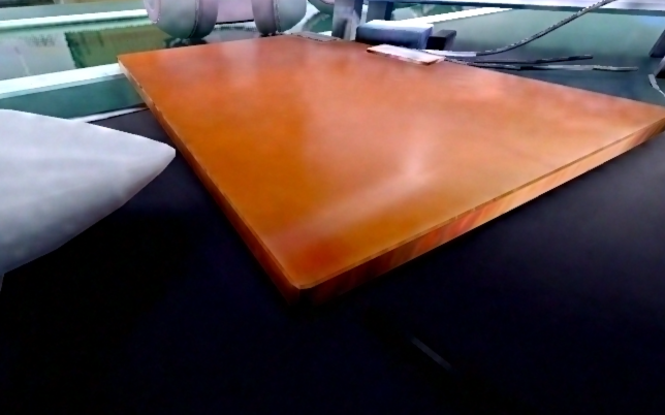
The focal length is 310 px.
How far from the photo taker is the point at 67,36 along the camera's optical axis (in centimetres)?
36.7

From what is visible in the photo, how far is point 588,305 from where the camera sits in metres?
0.080

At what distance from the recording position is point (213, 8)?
0.327m

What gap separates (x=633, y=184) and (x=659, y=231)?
1.08 inches

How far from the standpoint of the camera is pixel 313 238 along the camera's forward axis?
2.82 inches

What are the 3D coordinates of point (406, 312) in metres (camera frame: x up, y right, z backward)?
(-0.023, 0.013, -0.070)

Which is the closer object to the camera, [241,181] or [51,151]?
[51,151]

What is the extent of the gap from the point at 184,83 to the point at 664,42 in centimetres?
35.8

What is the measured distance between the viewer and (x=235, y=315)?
62 mm

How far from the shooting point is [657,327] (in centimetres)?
7.8

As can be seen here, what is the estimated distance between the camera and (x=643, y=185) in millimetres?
128

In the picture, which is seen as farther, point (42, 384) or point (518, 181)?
point (518, 181)

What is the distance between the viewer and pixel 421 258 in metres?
0.085

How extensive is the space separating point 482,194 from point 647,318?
3.9 centimetres

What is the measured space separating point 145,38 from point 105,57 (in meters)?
0.111

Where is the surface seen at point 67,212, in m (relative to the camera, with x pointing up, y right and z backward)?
(-0.001, -0.043, -0.041)

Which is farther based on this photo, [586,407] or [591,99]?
[591,99]
